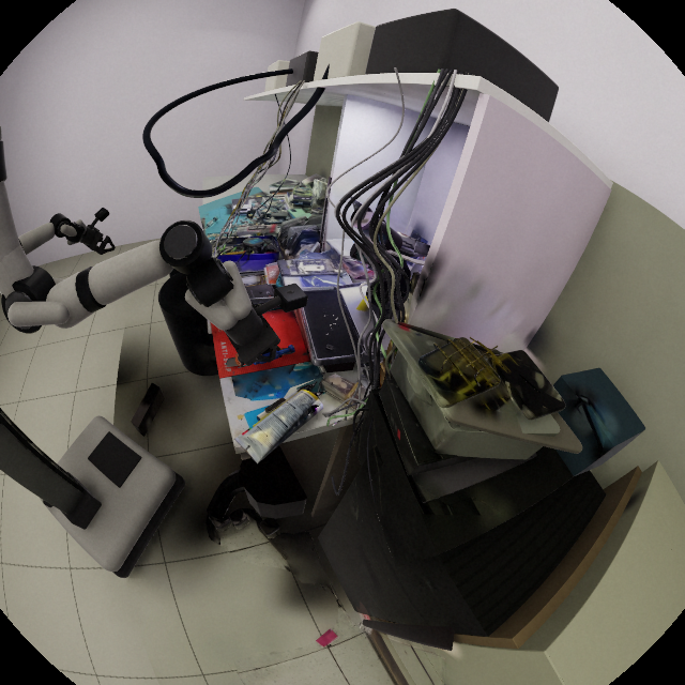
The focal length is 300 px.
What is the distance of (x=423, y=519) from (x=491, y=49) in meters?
0.580

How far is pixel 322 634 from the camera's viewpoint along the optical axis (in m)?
0.683

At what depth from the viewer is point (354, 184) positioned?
71.8 cm

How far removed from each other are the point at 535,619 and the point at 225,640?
1.010 metres

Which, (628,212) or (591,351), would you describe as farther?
(591,351)

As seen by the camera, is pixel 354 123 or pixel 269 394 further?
pixel 354 123

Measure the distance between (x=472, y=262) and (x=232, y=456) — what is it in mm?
1177

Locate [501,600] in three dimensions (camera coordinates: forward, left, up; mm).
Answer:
(248, -209, -340)

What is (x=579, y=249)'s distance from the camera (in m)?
0.457

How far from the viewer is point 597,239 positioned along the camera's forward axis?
432 millimetres

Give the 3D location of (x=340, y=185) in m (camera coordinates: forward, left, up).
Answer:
(0.704, 0.004, 0.407)

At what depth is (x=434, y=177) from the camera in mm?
720

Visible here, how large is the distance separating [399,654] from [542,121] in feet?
3.677

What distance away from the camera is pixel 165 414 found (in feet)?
3.965

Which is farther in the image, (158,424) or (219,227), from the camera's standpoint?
(158,424)

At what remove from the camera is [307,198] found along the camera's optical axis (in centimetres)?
110.8

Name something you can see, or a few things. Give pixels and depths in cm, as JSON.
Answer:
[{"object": "translucent storage box", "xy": [478, 416], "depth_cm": 28.2}]

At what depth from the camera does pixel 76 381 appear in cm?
118.1
